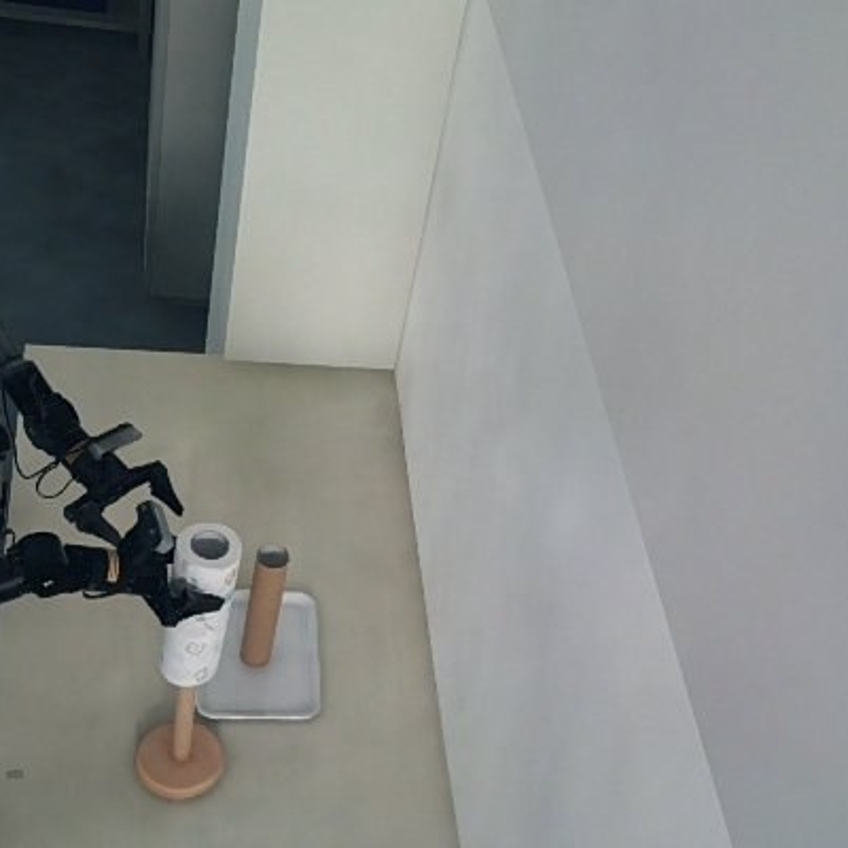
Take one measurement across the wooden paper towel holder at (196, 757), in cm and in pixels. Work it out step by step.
Actual size ≈ 12.4 cm
Edge pixels: (133, 763), (211, 729)
Apparent size = √((211 − 133)² + (763 − 729)²) = 85 px
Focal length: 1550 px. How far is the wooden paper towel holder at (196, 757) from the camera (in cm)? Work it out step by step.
Distance from the camera = focal length × actual size / apparent size = 1550 × 12.4 / 85 = 226.1 cm
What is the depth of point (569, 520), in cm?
189.3
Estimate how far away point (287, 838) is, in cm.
229.3
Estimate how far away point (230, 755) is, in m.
2.37
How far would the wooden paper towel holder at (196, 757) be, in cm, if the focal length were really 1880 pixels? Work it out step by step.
Distance from the camera = focal length × actual size / apparent size = 1880 × 12.4 / 85 = 274.3 cm
